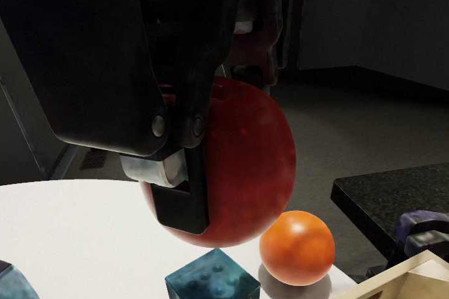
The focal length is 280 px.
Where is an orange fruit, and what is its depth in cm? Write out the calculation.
Position in the image: (305, 254)
Endpoints: (273, 275), (324, 223)
Span in the image = sqrt((324 - 273)^2 + (275 - 223)^2) = 73 px
Actual span ≈ 6.8 cm
Depth = focal length * actual span / span in the image = 280 * 6.8 / 73 = 26.1 cm
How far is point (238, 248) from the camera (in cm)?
32.5
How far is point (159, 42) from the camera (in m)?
0.092
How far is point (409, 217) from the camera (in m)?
0.331
